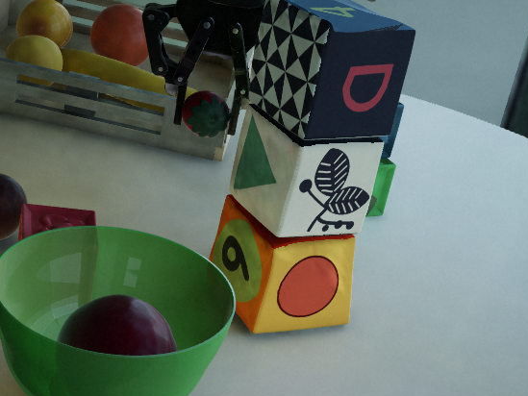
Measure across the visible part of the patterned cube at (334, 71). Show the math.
Physical size ≈ 10.8 cm
Edge pixels: (254, 52), (401, 87)
Size in the image = sqrt((401 - 254)^2 + (87 - 52)^2) = 151 px
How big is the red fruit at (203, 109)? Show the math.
Physical size ≈ 4.2 cm
Edge pixels: (192, 94), (219, 132)
Size in the image = sqrt((219 - 192)^2 + (132 - 94)^2) = 47 px
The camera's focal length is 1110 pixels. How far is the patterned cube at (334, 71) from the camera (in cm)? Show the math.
Depth = focal length * physical size / size in the image = 1110 * 10.8 / 151 = 79.4 cm
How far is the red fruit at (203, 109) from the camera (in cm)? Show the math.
Depth = focal length * physical size / size in the image = 1110 * 4.2 / 47 = 99.2 cm
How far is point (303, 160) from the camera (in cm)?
76.2
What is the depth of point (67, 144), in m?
1.06
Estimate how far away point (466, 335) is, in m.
0.90
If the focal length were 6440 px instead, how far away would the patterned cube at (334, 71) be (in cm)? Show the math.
Depth = focal length * physical size / size in the image = 6440 * 10.8 / 151 = 460.6 cm
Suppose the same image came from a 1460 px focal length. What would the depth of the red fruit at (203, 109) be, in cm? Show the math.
Depth = focal length * physical size / size in the image = 1460 * 4.2 / 47 = 130.5 cm
